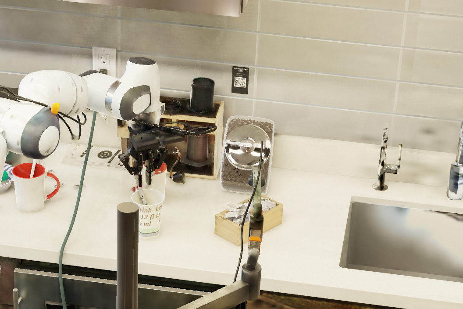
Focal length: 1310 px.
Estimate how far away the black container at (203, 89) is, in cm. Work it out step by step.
True size ≈ 11.0 cm
Edges: (201, 114), (202, 76)
Size in pixels = sqrt((202 - 201)^2 + (114 - 76)^2) = 38 px
Depth = focal length * true size / size in pixels = 1310 * 11.0 / 38 = 379.2 cm
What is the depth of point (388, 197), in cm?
375.5
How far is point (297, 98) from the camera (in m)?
3.78
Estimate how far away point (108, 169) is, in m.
3.85
